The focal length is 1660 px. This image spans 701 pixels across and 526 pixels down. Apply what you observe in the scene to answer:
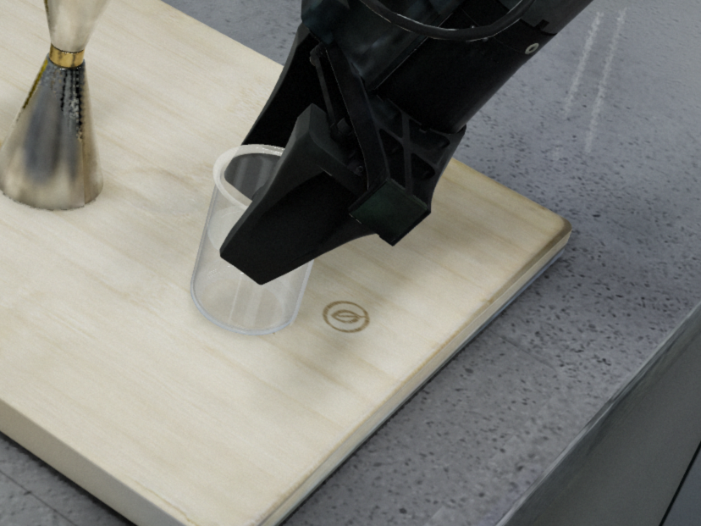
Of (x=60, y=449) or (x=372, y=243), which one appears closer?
(x=60, y=449)

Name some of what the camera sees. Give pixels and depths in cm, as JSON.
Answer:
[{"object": "silver metal jigger", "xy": [32, 154], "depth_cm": 66.6}]

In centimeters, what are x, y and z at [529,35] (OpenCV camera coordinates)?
(6.0, -7.6, 55.7)

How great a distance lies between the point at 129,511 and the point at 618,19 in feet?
1.720

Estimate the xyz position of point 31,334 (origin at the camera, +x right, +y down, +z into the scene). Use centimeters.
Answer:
(-11.8, 2.7, 61.3)

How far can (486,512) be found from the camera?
62.4cm

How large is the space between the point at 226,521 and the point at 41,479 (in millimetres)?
71

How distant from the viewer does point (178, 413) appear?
598 mm

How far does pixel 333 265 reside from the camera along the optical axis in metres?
0.690

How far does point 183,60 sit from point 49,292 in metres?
0.193

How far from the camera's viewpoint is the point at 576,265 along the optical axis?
76.8 centimetres

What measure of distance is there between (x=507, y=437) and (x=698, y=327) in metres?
0.175

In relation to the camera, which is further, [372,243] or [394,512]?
[372,243]

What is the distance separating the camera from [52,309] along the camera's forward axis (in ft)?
2.059

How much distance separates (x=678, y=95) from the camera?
92.3 centimetres

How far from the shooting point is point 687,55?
96.4 cm

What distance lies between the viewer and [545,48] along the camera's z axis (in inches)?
36.63

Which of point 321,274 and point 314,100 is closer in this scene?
point 314,100
